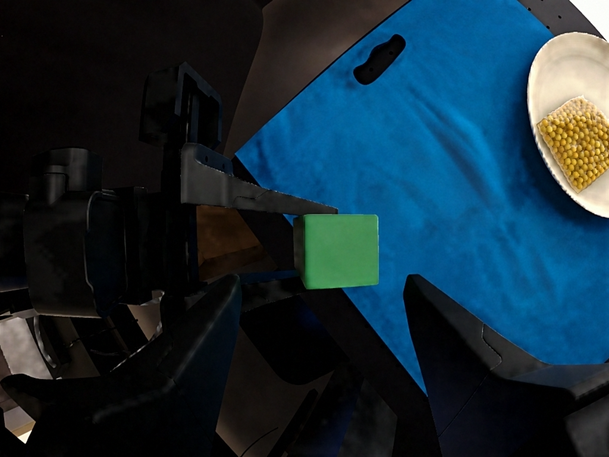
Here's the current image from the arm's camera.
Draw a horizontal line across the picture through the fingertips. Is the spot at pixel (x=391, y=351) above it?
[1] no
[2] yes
1
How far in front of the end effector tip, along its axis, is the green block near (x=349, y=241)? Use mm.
15mm
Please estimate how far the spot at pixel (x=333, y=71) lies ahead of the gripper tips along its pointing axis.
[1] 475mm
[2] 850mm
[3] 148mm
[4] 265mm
4
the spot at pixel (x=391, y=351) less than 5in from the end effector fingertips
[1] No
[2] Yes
1
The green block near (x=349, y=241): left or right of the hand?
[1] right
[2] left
1
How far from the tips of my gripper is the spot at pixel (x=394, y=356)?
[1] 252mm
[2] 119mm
1
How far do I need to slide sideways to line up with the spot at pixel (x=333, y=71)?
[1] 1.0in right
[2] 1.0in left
1
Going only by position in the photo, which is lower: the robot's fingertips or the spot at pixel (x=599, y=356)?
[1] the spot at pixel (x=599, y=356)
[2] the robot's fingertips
1
